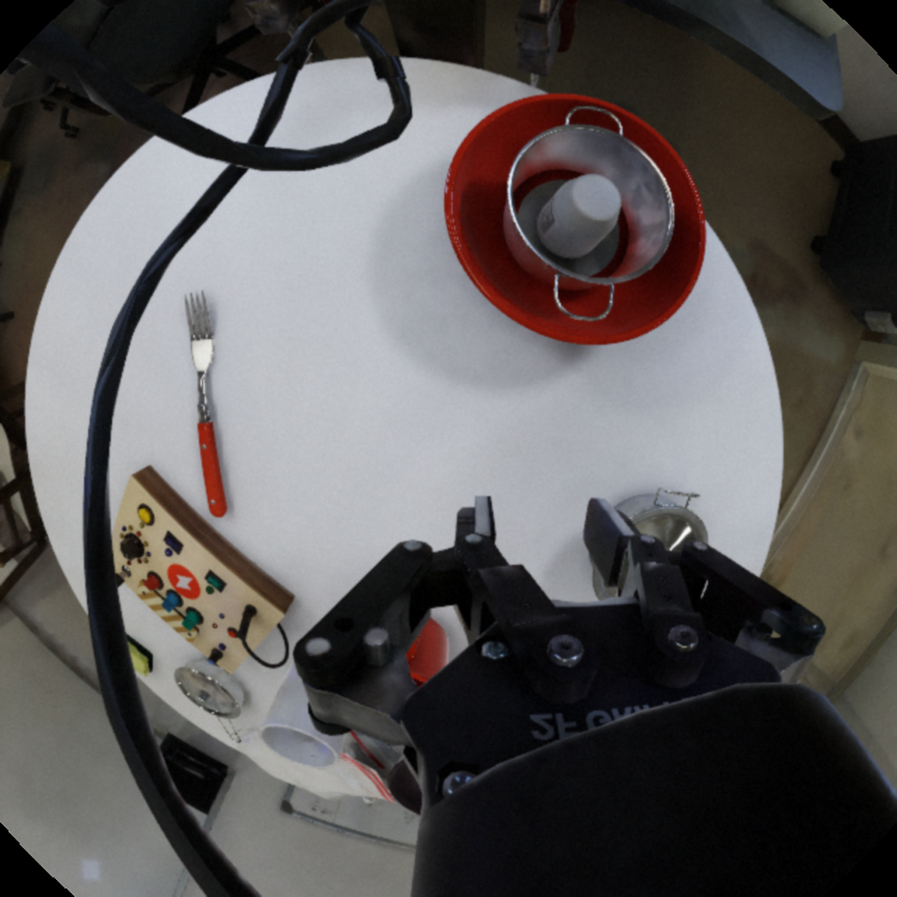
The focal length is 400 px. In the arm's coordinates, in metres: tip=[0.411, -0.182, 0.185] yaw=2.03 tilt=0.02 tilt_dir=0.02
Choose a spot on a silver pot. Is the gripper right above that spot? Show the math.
Silver pot: at (604, 153)
Going straight down, the gripper lands at: (509, 437)
Error right in the image ≈ 0.047 m
Error up in the image ≈ 0.193 m
Image right, in the arm's axes = (cos(yaw), sin(yaw)) = (cos(2.03), sin(2.03)) = (-0.443, 0.896)
Image up, in the arm's axes = (-sin(yaw), cos(yaw)) = (-0.896, -0.443)
Move = error right × image right + error up × image up = 0.047 × (-0.443, 0.896) + 0.193 × (-0.896, -0.443) = (-0.194, -0.043) m
Goal = tip + move = (0.411, -0.182) + (-0.194, -0.043) = (0.217, -0.225) m
Length of the move = √((-0.194)² + (-0.043)²) = 0.199 m
Lined up (within 0.02 m)? 0.199 ≥ 0.02, so no
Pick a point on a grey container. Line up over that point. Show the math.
Grey container: at (582, 208)
Going straight down, the gripper lands at: (509, 437)
Error right in the image ≈ 0.024 m
Error up in the image ≈ 0.143 m
Image right, in the arm's axes = (cos(yaw), sin(yaw)) = (cos(2.03), sin(2.03)) = (-0.443, 0.896)
Image up, in the arm's axes = (-sin(yaw), cos(yaw)) = (-0.896, -0.443)
Move = error right × image right + error up × image up = 0.024 × (-0.443, 0.896) + 0.143 × (-0.896, -0.443) = (-0.139, -0.042) m
Goal = tip + move = (0.411, -0.182) + (-0.139, -0.042) = (0.272, -0.224) m
Length of the move = √((-0.139)² + (-0.042)²) = 0.145 m
Already lined up (within 0.02 m)? 0.145 ≥ 0.02, so no
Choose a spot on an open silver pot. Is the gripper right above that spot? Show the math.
Open silver pot: at (644, 499)
Going straight down, the gripper lands at: (509, 437)
Error right in the image ≈ 0.108 m
Error up in the image ≈ -0.041 m
Image right, in the arm's axes = (cos(yaw), sin(yaw)) = (cos(2.03), sin(2.03)) = (-0.443, 0.896)
Image up, in the arm's axes = (-sin(yaw), cos(yaw)) = (-0.896, -0.443)
Move = error right × image right + error up × image up = 0.108 × (-0.443, 0.896) + (-0.041) × (-0.896, -0.443) = (-0.011, 0.115) m
Goal = tip + move = (0.411, -0.182) + (-0.011, 0.115) = (0.400, -0.067) m
Length of the move = √((-0.011)² + 0.115²) = 0.116 m
Lined up (within 0.02 m)? 0.116 ≥ 0.02, so no
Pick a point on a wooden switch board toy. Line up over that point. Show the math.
Wooden switch board toy: at (226, 617)
Going straight down, the gripper lands at: (509, 437)
Error right in the image ≈ -0.255 m
Error up in the image ≈ -0.182 m
Image right, in the arm's axes = (cos(yaw), sin(yaw)) = (cos(2.03), sin(2.03)) = (-0.443, 0.896)
Image up, in the arm's axes = (-sin(yaw), cos(yaw)) = (-0.896, -0.443)
Move = error right × image right + error up × image up = -0.255 × (-0.443, 0.896) + (-0.182) × (-0.896, -0.443) = (0.276, -0.148) m
Goal = tip + move = (0.411, -0.182) + (0.276, -0.148) = (0.687, -0.330) m
Length of the move = √(0.276² + (-0.148)²) = 0.313 m
Already lined up (within 0.02 m)? 0.313 ≥ 0.02, so no
